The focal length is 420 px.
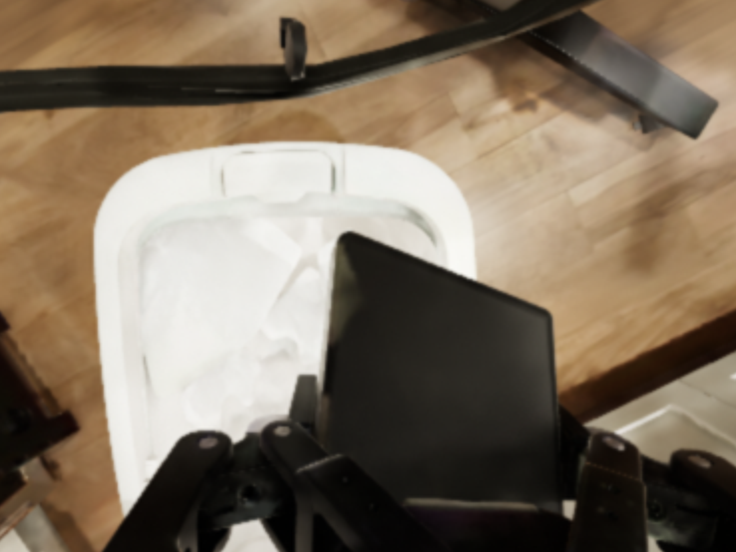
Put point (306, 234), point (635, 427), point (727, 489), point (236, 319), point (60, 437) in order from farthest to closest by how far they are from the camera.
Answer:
point (60, 437) → point (635, 427) → point (306, 234) → point (236, 319) → point (727, 489)

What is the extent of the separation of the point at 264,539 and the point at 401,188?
309 mm

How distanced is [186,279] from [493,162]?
72.2cm

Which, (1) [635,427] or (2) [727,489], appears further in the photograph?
(1) [635,427]

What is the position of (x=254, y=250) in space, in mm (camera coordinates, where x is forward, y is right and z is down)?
(409, -115, -26)

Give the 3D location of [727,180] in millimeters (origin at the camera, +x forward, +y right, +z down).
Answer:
(932, 763, -206)

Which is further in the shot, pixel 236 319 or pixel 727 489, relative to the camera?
pixel 236 319

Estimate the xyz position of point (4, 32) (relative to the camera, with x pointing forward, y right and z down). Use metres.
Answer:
(0.810, -0.747, -0.499)

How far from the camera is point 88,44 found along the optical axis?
82.2 cm

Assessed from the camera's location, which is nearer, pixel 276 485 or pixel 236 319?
pixel 276 485

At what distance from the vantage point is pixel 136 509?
0.08 meters

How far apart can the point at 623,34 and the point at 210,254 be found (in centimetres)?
95.8

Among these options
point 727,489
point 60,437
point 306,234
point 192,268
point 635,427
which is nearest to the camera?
point 727,489

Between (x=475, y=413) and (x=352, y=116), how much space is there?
32.97 inches

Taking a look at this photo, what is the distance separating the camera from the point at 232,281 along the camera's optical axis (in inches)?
16.32

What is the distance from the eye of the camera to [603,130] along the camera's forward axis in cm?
90.3

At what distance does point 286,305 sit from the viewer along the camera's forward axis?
56.0 centimetres

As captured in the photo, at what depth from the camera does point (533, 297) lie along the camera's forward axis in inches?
37.31

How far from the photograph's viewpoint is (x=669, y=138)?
2.996ft

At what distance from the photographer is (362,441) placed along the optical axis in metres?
0.12

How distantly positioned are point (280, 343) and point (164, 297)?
25.2 centimetres

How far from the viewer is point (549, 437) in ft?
0.42

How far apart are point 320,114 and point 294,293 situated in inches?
18.90
